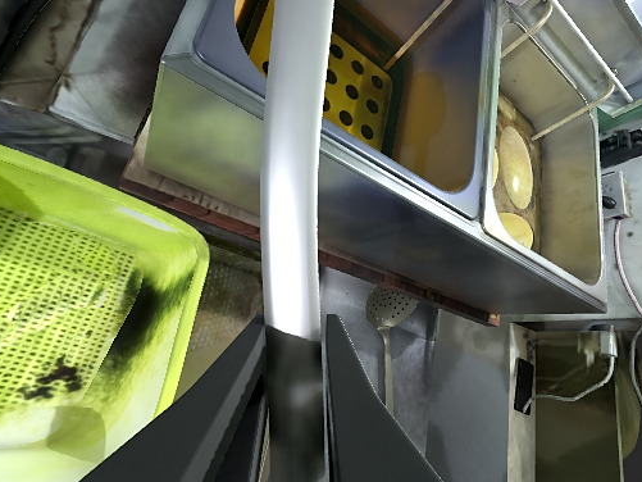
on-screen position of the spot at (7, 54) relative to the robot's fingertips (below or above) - above
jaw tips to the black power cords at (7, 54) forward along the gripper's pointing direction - 10.5 inches
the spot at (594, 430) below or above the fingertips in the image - below
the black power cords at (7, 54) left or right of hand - left
